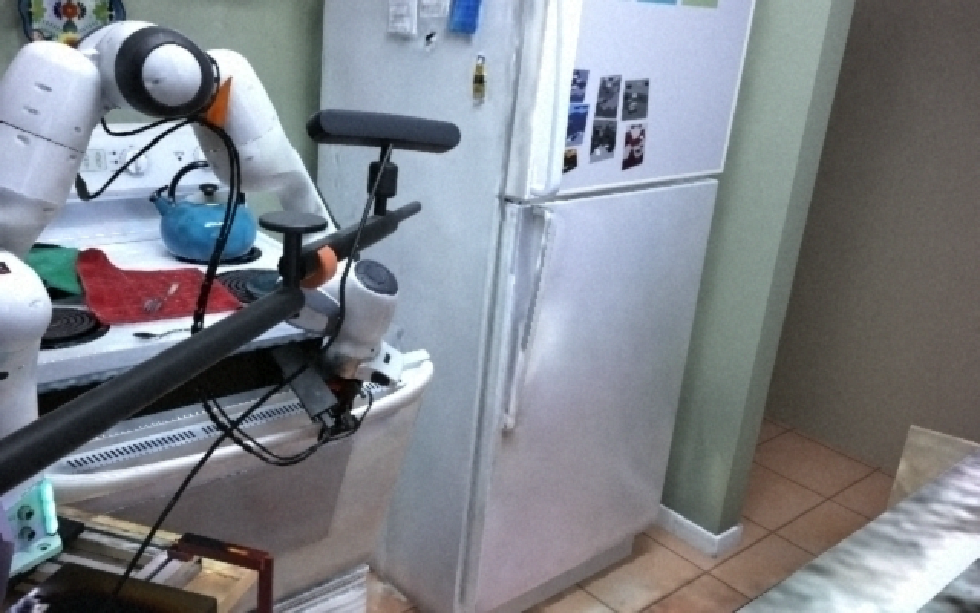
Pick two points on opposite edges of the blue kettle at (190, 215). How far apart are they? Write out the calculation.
Actual size ≈ 12.5 cm
Endpoints: (159, 229), (213, 205)
Apparent size = √((213 − 159)² + (229 − 205)²) = 59 px
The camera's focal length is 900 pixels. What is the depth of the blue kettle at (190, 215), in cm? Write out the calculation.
Distance = focal length × actual size ÷ apparent size = 900 × 12.5 ÷ 59 = 190.7 cm
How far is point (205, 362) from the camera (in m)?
0.66
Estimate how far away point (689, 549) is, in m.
2.68
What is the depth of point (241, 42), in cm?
216.2
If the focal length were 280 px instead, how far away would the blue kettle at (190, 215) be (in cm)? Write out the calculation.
Distance = focal length × actual size ÷ apparent size = 280 × 12.5 ÷ 59 = 59.3 cm
